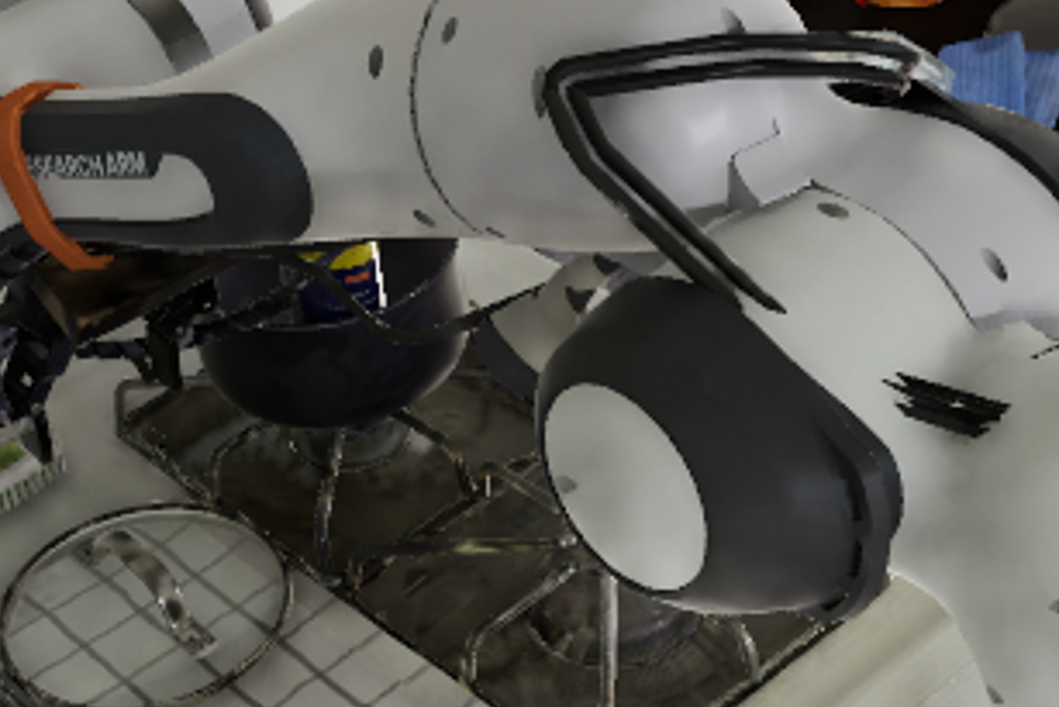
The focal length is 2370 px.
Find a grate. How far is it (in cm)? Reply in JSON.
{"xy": [367, 550], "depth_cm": 130.2}
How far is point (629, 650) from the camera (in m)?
1.274
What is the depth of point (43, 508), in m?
1.415
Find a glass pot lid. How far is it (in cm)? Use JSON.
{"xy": [84, 598], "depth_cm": 132.1}
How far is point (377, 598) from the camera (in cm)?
134.4
